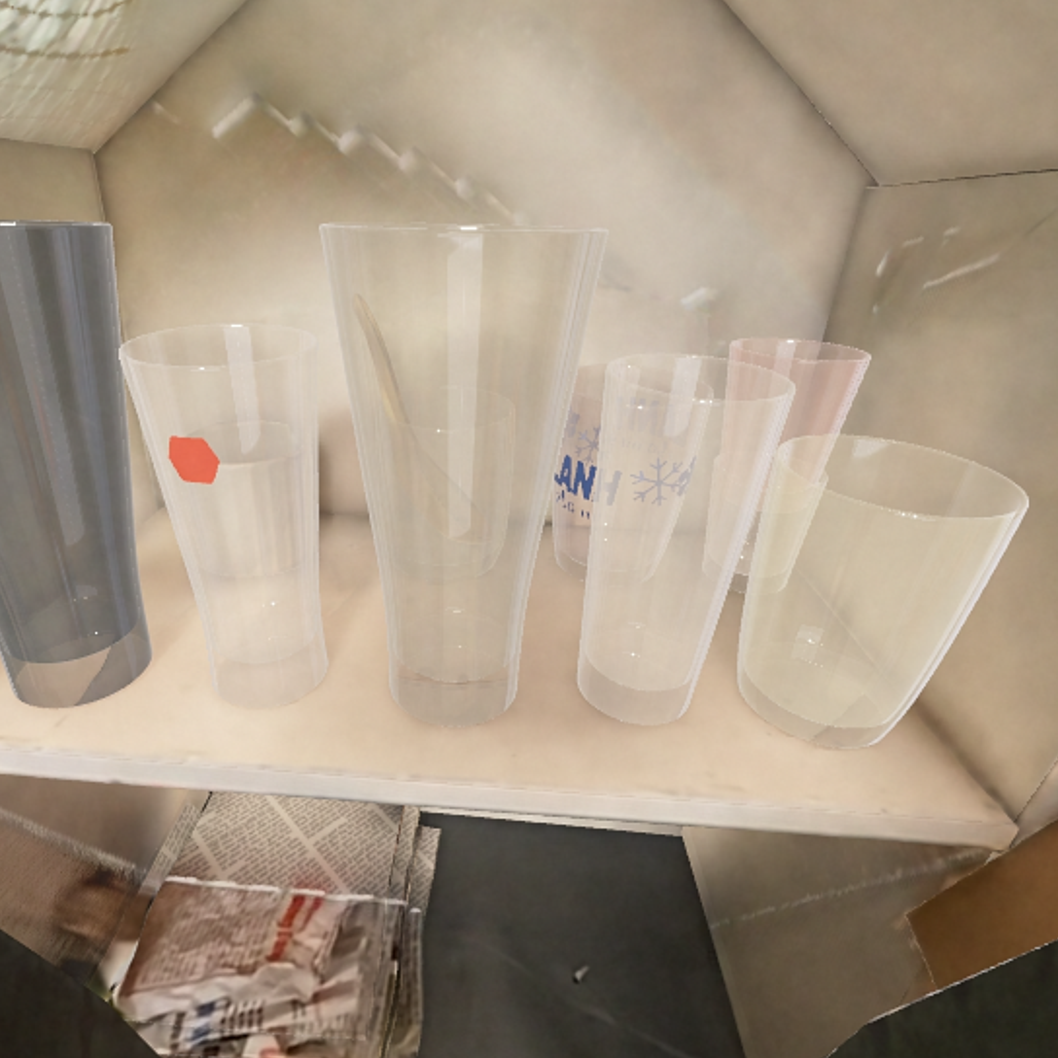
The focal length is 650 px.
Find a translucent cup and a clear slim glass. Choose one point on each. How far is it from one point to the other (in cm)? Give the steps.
Translucent cup: at (876, 613), depth: about 20.9 cm
Clear slim glass: at (257, 563), depth: about 22.5 cm
Difference across the image: about 20.4 cm
Depth difference = 22.5 - 20.9 = 1.6 cm
Total distance = sqrt(difference across the image^2 + depth difference^2) = sqrt(20.4^2 + 1.6^2) = 20.5 cm
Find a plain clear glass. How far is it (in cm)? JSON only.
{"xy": [675, 553], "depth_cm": 21.2}
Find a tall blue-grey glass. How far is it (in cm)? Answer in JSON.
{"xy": [4, 364], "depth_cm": 19.2}
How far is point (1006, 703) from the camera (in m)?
0.224
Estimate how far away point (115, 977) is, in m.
0.398
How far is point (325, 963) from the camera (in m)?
0.403
